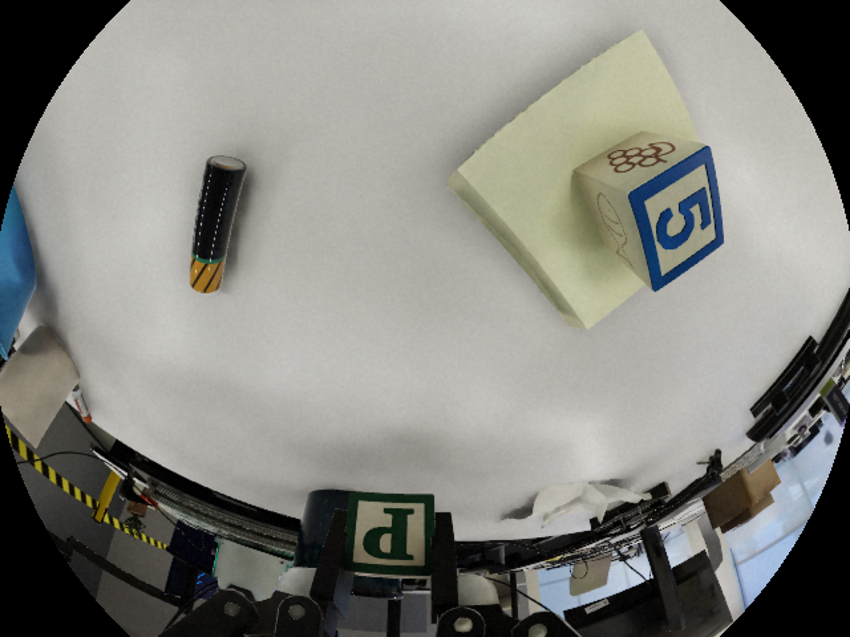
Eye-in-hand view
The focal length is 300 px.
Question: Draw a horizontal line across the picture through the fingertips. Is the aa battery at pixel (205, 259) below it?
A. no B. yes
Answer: A

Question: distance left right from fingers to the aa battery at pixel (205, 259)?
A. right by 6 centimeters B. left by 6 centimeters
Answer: B

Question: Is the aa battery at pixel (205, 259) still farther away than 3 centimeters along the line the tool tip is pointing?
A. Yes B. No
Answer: B

